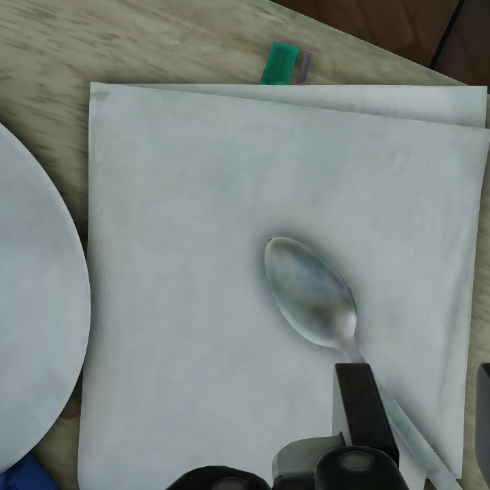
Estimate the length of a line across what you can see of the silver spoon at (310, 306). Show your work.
Actual span ≈ 2.7 cm
Opposite edges: (288, 321), (346, 282)
Span in pixels = √((346 - 288)² + (321 - 282)²) = 70 px
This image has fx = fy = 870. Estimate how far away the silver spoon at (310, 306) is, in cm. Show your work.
Distance from the camera = focal length × actual span / span in pixels = 870 × 2.7 / 70 = 33.6 cm
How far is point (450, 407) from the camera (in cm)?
36.2
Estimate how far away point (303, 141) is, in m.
0.33
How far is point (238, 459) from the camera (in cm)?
35.8
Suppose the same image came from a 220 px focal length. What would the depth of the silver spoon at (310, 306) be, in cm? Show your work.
Distance from the camera = focal length × actual span / span in pixels = 220 × 2.7 / 70 = 8.5 cm
